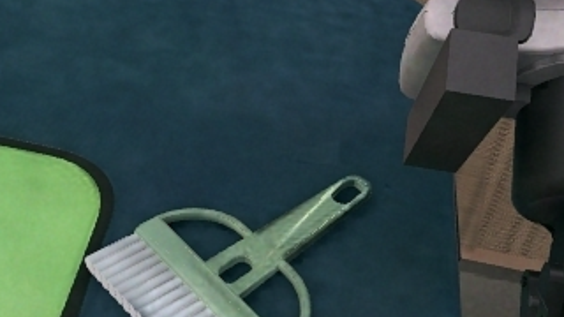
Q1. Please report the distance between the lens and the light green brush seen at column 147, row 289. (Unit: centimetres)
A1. 38.9 centimeters

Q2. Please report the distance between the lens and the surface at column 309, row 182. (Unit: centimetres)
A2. 46.3 centimeters

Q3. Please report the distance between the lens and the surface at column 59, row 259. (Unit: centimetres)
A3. 40.8 centimeters

